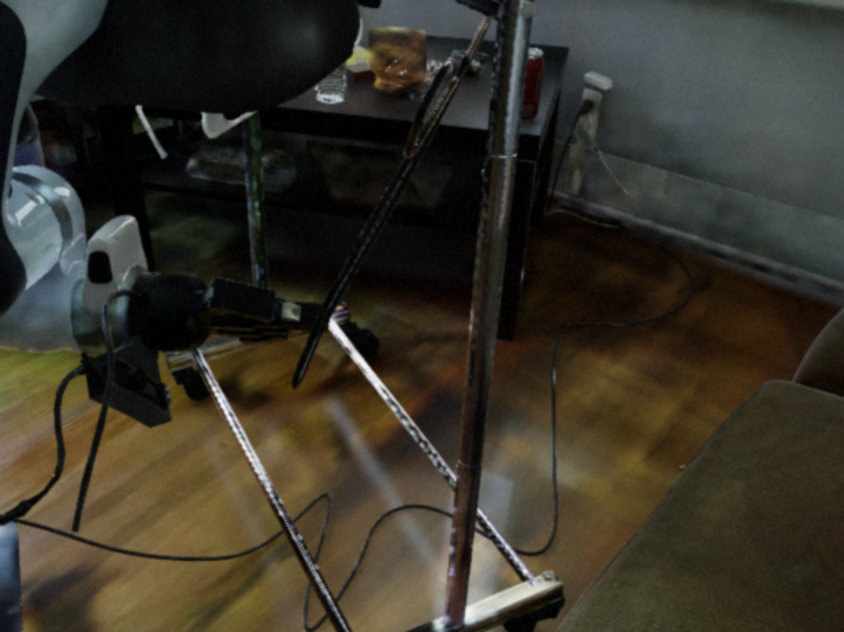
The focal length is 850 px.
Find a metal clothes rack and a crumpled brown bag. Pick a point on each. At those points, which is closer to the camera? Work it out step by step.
Metal clothes rack: pixel (494, 211), depth ≈ 72.8 cm
Crumpled brown bag: pixel (396, 64), depth ≈ 165.9 cm
Comparison: 72.8 < 165.9
Closer: metal clothes rack
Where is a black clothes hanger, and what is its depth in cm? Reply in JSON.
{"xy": [344, 285], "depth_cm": 77.9}
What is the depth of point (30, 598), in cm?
122.5
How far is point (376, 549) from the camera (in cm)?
130.6
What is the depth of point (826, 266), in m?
1.87
